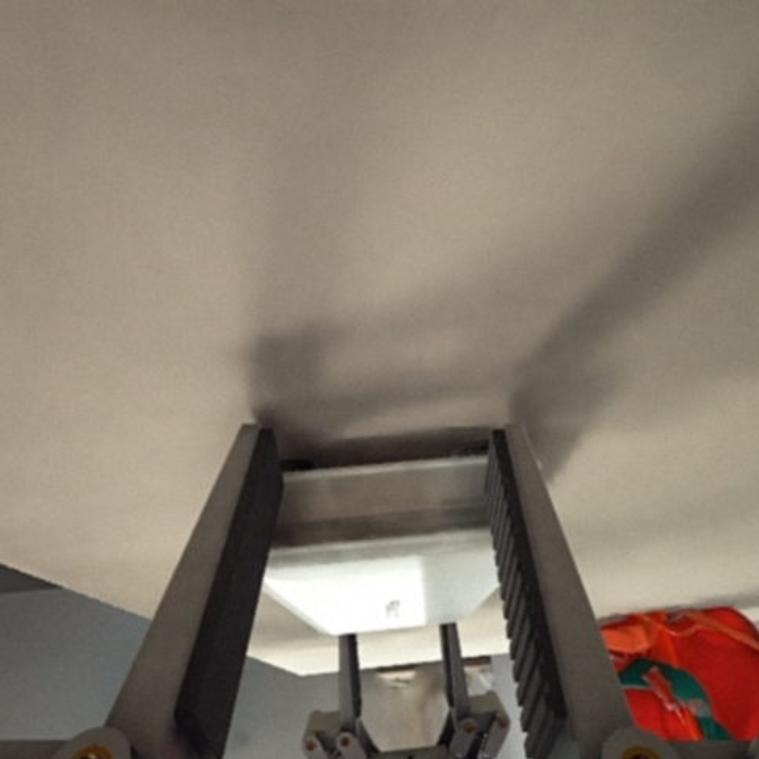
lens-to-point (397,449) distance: 15.7 cm
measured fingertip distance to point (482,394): 2.8 cm
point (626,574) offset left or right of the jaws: right: 16.5 cm
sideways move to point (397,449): right: 0.3 cm
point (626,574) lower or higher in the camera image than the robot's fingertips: lower
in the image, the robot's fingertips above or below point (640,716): above
